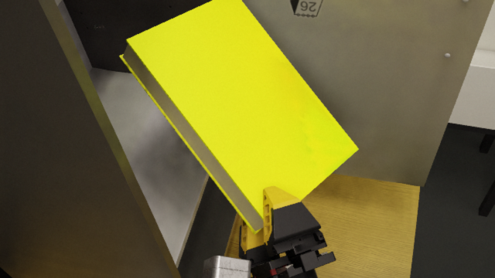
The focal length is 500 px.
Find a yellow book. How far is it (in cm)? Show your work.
Position in the image: (213, 52)
Edges: (174, 17), (307, 193)
Apparent span = sqrt((307 - 174)^2 + (193 - 17)^2) = 221 px
Actual span ≈ 26.3 cm
Distance from the camera = focal length * actual span / apparent span = 500 * 26.3 / 221 = 59.5 cm
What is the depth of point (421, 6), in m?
0.663
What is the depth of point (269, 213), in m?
0.537
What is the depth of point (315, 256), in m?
0.524
